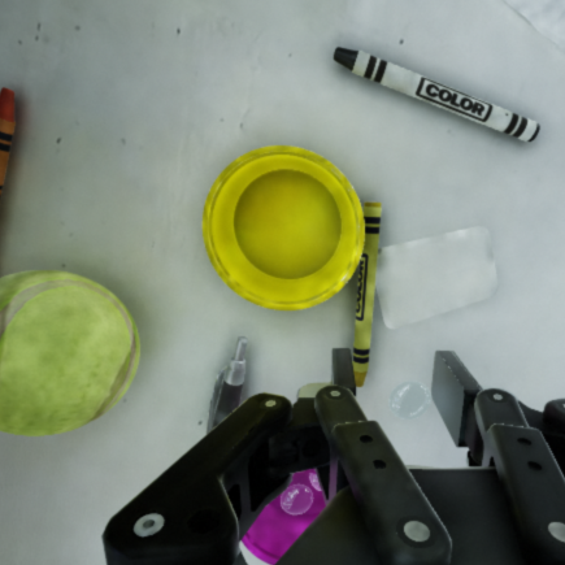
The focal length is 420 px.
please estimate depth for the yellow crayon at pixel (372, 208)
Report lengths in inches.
I'd estimate 6.9 inches.
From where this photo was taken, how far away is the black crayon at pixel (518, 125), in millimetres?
I'd say 164 millimetres.
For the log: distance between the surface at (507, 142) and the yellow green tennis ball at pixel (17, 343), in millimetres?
approx 200 millimetres
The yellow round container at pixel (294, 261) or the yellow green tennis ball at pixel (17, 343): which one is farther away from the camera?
It's the yellow round container.
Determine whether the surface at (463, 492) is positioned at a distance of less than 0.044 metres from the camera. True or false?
false
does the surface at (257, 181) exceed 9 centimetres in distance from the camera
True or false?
true
